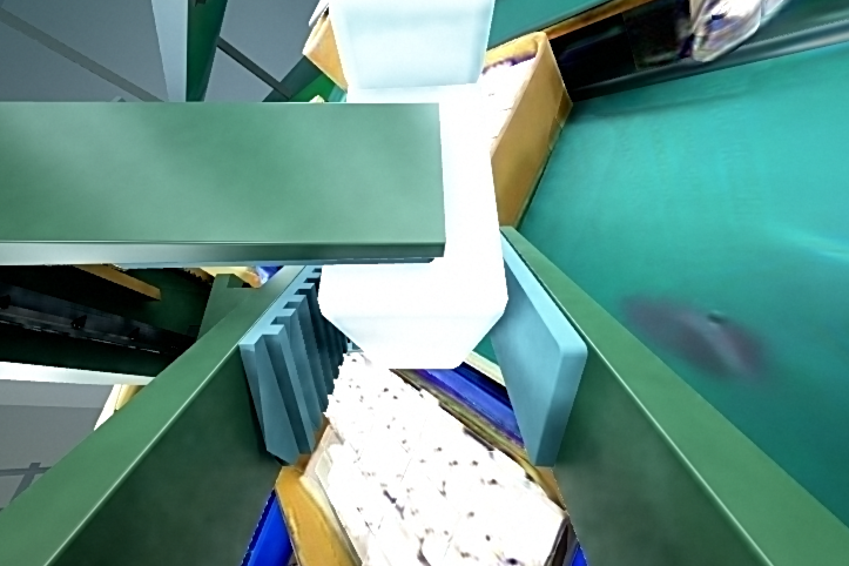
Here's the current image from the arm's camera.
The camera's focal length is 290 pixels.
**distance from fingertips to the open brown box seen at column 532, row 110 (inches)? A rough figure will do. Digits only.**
10

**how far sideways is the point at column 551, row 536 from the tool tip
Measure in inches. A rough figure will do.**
right: 4

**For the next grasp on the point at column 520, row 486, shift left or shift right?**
right

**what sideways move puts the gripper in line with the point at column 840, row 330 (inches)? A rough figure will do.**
right: 8

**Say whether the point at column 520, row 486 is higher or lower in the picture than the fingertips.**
lower

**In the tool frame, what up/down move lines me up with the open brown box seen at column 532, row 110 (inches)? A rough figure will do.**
up: 2

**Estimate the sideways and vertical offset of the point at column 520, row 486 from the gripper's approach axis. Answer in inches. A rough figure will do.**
right: 3; down: 8

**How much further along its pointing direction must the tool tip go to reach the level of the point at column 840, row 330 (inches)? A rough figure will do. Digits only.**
2

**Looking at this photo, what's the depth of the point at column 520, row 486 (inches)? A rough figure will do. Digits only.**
9

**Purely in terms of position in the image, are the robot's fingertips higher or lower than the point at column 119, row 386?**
higher

